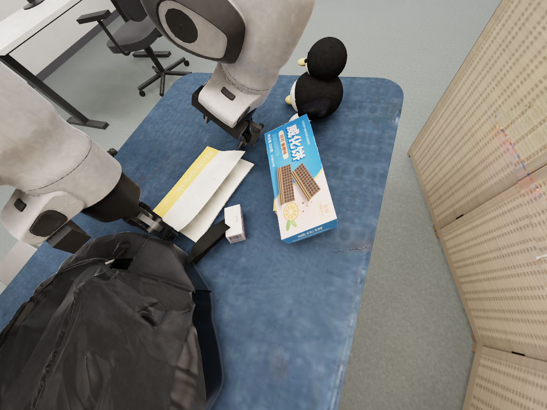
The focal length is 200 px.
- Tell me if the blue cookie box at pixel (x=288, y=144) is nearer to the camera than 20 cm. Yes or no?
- no
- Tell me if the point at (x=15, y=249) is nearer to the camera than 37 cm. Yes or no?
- no
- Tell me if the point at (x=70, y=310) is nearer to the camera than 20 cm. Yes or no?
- no
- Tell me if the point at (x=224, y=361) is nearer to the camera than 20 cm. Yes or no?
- no
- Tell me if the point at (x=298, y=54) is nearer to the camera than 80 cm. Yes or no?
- no
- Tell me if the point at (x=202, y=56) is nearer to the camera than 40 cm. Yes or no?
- yes
